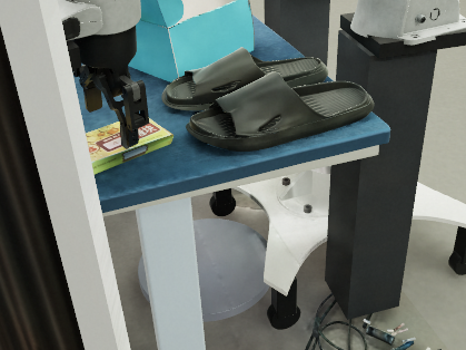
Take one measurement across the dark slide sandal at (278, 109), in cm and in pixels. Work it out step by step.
Real size ≈ 10.5 cm
Edge pixels: (268, 73), (287, 142)
Size in the image = √((287 - 268)² + (142 - 73)²) = 72 px
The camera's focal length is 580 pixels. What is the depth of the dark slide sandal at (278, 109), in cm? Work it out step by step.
Distance = focal length · real size / size in the image = 580 · 10.5 / 72 = 84.6 cm
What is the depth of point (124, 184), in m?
0.718
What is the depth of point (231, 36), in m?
1.014
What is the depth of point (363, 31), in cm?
107.0
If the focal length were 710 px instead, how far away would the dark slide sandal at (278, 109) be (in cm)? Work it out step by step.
Distance = focal length · real size / size in the image = 710 · 10.5 / 72 = 103.5 cm
